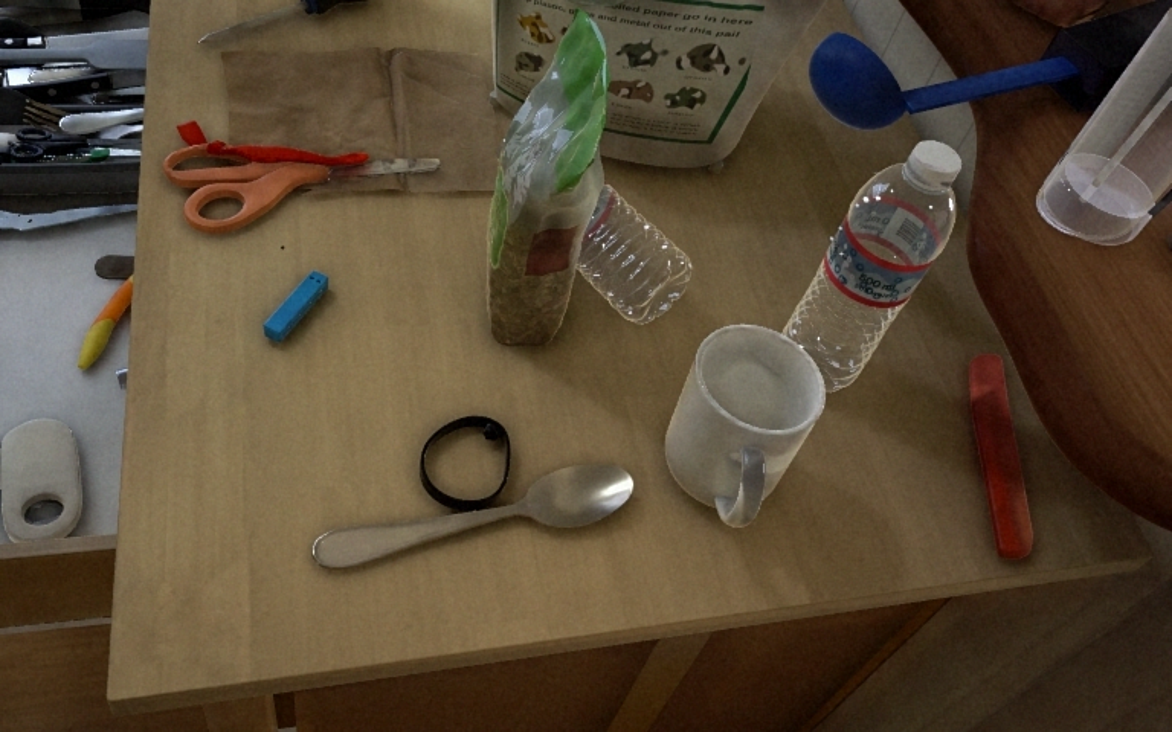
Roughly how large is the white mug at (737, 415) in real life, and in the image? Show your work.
Real span ~ 11.3 cm
Endpoints: (689, 493), (787, 337)
Span in the image = sqrt((787 - 689)**2 + (493 - 337)**2) = 184 px
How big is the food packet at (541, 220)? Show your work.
Real span ~ 22.0 cm
Endpoints: (518, 345), (582, 10)
Span in the image = sqrt((582 - 518)**2 + (345 - 10)**2) = 341 px
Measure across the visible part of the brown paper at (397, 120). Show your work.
Real span ~ 20.6 cm
Endpoints: (228, 122), (495, 119)
Span in the image = sqrt((495 - 228)**2 + (122 - 119)**2) = 267 px
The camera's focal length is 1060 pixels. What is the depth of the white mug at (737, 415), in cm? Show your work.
Distance = focal length * real span / span in the image = 1060 * 11.3 / 184 = 65.1 cm
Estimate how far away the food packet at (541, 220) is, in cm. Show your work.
Distance = focal length * real span / span in the image = 1060 * 22.0 / 341 = 68.4 cm
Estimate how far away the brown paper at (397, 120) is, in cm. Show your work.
Distance = focal length * real span / span in the image = 1060 * 20.6 / 267 = 81.8 cm
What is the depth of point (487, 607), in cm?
60.0
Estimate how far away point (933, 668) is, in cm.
98.5
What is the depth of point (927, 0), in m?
0.83
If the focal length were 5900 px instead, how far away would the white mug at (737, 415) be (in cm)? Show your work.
Distance = focal length * real span / span in the image = 5900 * 11.3 / 184 = 362.3 cm
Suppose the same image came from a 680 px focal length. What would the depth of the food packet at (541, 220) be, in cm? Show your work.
Distance = focal length * real span / span in the image = 680 * 22.0 / 341 = 43.9 cm
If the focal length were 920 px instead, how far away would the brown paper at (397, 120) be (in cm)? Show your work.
Distance = focal length * real span / span in the image = 920 * 20.6 / 267 = 71.0 cm
